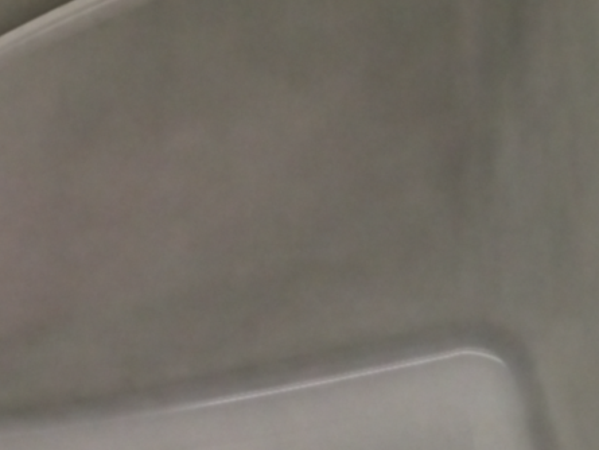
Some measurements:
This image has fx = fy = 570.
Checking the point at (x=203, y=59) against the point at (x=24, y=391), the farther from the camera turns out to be the point at (x=24, y=391).
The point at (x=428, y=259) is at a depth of 0.153 metres.
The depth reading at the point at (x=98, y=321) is 0.157 metres.
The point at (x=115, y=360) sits 0.169 metres from the camera.
